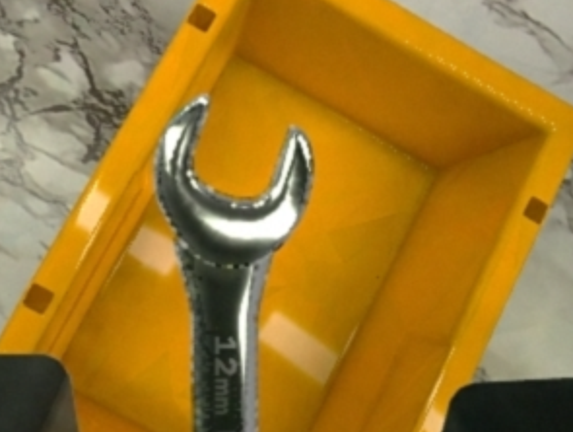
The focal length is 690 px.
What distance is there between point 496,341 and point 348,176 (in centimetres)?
9.0

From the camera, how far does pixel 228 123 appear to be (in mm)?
272

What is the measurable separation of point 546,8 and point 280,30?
13.6cm

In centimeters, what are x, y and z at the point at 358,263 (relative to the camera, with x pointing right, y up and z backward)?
(2.8, -1.9, -27.6)

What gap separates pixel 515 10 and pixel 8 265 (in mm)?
233

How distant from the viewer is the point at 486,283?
20.2 centimetres

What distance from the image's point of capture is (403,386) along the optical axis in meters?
0.214

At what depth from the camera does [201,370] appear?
0.113 metres

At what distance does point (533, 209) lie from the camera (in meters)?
0.217

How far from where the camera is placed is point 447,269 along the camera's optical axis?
0.226m

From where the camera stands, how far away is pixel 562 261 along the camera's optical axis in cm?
29.6

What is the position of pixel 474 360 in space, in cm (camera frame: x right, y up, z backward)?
(5.3, -4.1, -19.9)

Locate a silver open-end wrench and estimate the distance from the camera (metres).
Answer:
(222, 351), 0.112 metres

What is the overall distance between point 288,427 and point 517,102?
143mm

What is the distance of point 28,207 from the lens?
0.256 m
